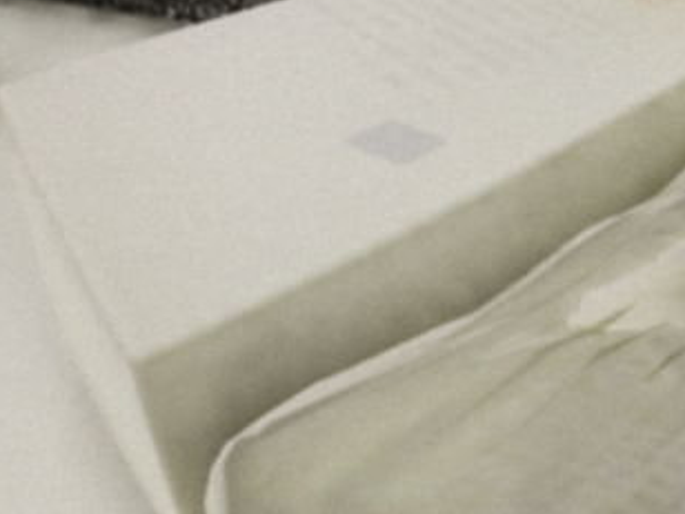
Find the distance between point 356,319 and point 54,185. [cm]
=> About 3.7 cm.
How far off is point 312,38 from point 152,290 (cm)?
=> About 5.3 cm.
What's the camera's distance to point 152,290 (cm)?
=> About 6.9 cm.
the depth at point 363,281 (cm)?
=> About 7.7 cm.
